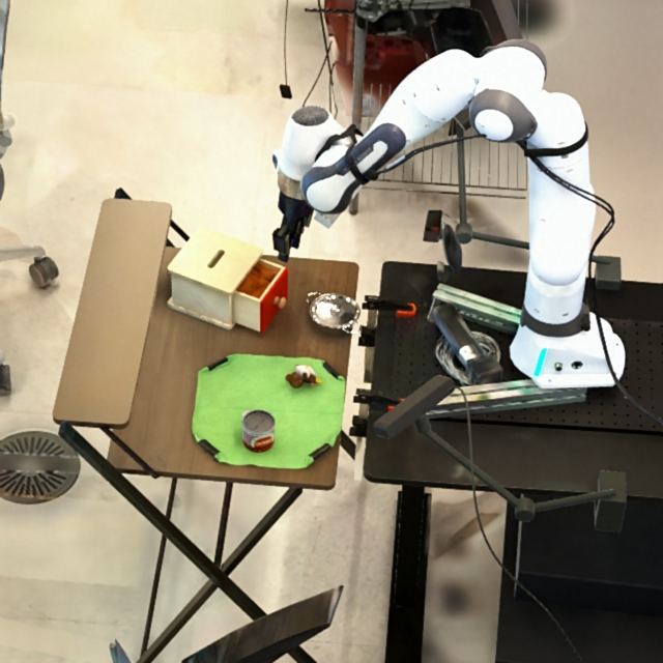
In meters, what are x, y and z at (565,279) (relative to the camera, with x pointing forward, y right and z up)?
(4.106, 0.428, 0.096)

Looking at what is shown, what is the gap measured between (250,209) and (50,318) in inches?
25.57

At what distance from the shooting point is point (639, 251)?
19.284 ft

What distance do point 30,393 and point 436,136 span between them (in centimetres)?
143.2

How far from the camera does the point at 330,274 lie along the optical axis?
15.568ft

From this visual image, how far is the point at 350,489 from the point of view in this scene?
526.3 centimetres

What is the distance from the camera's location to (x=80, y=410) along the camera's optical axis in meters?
4.28

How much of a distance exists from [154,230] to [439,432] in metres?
0.76

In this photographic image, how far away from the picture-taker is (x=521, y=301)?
4.61m

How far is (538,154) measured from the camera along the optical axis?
4.00m

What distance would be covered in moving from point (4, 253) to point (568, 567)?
170.3 centimetres

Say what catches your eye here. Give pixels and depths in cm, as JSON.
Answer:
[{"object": "grey office chair", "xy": [40, 277], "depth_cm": 566.2}, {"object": "silver pot lid", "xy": [336, 310], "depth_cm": 461.0}, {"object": "wooden box", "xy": [208, 260], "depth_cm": 460.4}, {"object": "dark grey handheld controller", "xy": [479, 373], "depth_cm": 436.3}]

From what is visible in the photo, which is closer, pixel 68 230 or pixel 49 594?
pixel 49 594

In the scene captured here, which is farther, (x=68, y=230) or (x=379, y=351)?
(x=68, y=230)

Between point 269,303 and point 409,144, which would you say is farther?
point 269,303

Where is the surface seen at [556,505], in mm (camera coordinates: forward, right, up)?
(4093, 411, -317)

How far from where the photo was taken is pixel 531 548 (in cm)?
481.0

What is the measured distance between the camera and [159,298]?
4679 millimetres
